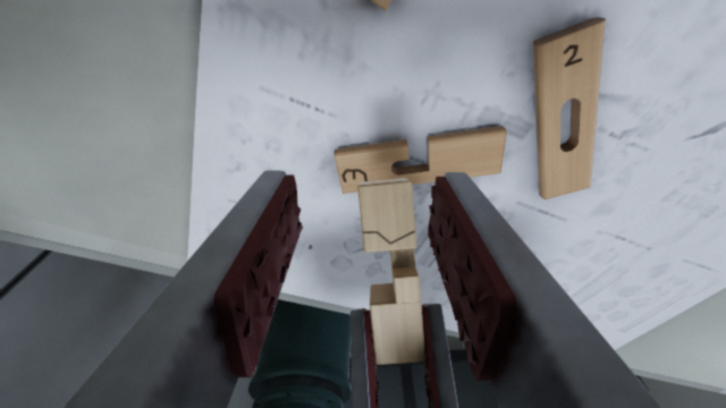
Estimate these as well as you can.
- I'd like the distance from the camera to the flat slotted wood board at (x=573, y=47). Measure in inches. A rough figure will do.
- 5 inches.
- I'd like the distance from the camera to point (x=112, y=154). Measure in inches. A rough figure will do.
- 7 inches.
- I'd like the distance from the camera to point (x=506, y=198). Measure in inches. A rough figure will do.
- 8 inches.
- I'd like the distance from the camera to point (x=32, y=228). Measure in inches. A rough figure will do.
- 8 inches.
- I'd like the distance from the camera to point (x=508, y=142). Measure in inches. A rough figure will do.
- 7 inches.
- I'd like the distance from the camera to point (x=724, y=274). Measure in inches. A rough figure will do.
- 10 inches.
